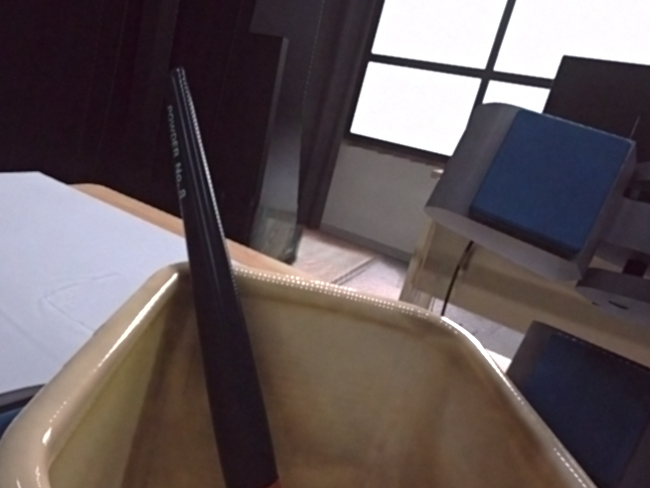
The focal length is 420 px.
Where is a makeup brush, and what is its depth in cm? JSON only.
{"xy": [252, 472], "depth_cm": 9.0}
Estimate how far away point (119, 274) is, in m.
0.375
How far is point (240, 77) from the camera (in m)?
1.696
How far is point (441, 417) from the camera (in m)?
0.104
